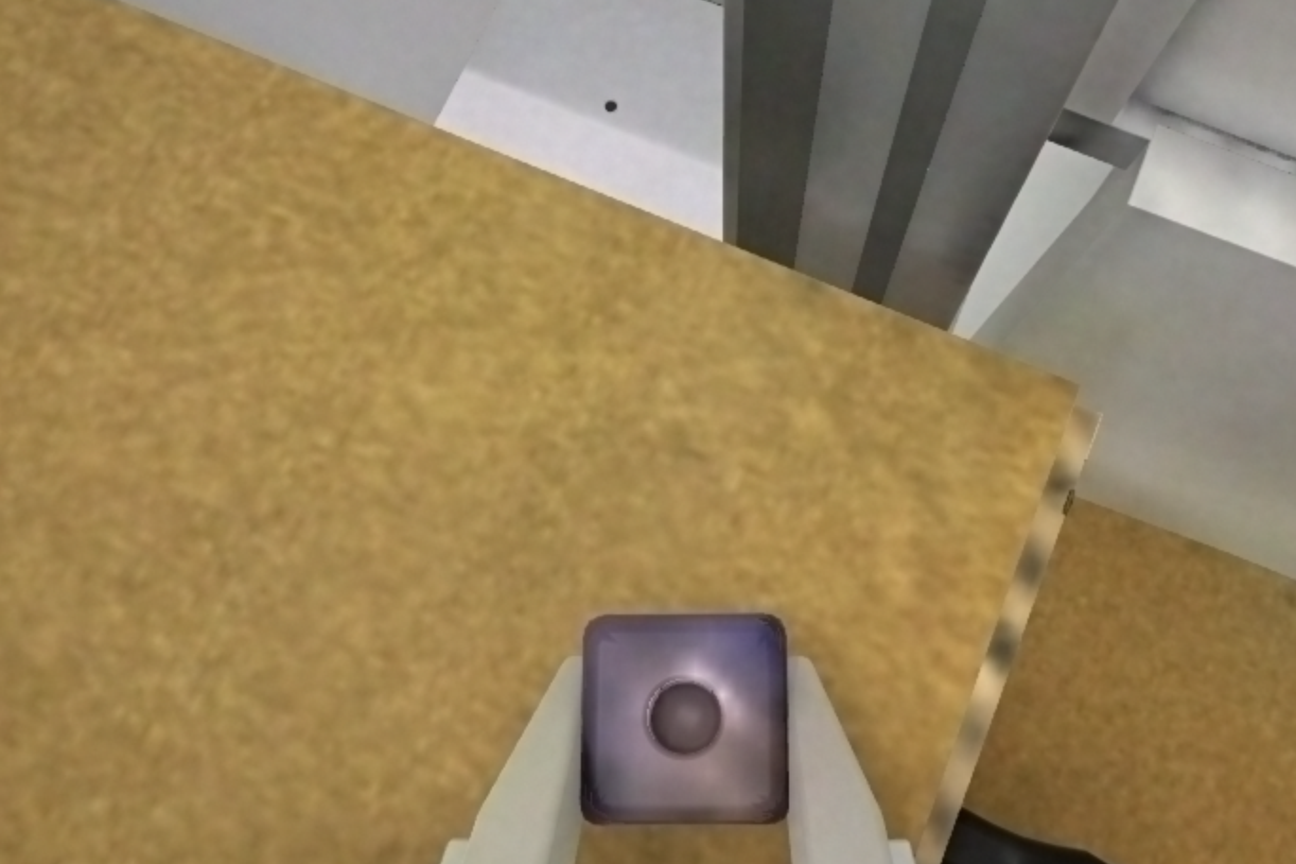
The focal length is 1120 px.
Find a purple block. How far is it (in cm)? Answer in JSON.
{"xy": [676, 753], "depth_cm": 18.1}
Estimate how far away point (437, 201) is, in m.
0.285
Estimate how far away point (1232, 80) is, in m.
0.249
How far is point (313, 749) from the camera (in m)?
0.253
